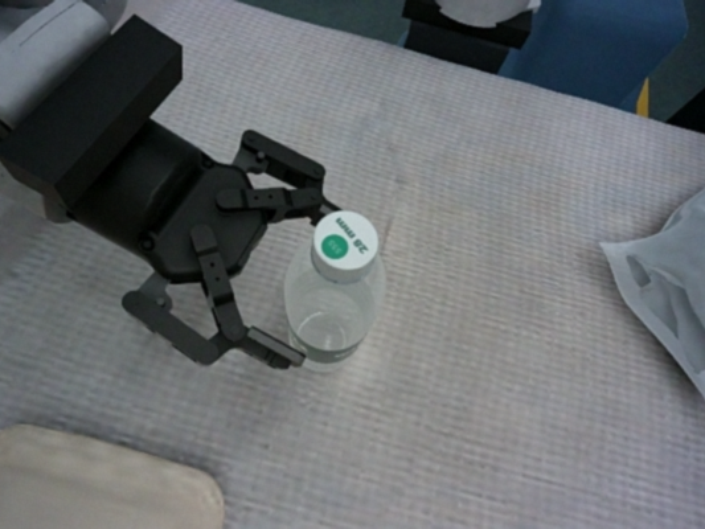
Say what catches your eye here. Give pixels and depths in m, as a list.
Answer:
- clear water bottle (328,316): 0.224 m

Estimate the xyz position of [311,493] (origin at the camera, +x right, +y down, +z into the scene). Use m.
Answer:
(-0.034, 0.187, 0.348)

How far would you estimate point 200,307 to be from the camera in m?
0.394

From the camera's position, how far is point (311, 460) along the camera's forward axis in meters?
0.357

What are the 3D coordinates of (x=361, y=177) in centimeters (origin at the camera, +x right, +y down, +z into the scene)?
(1.0, -9.6, 47.4)

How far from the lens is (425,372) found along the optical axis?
1.310ft

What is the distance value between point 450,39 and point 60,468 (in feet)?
2.099

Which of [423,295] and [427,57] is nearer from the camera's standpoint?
[423,295]

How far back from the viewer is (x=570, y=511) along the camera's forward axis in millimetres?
370

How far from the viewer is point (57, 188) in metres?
0.170

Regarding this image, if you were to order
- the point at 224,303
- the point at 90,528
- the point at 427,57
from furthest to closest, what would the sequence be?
the point at 427,57
the point at 90,528
the point at 224,303

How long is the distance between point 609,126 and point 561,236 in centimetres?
19.1

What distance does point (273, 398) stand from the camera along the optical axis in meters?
0.372

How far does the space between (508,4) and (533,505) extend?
57.3 centimetres

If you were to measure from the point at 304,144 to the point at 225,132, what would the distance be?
0.089 metres

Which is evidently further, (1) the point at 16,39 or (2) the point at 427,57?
(2) the point at 427,57

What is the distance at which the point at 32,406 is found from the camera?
345 mm

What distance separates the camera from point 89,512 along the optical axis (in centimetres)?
29.5
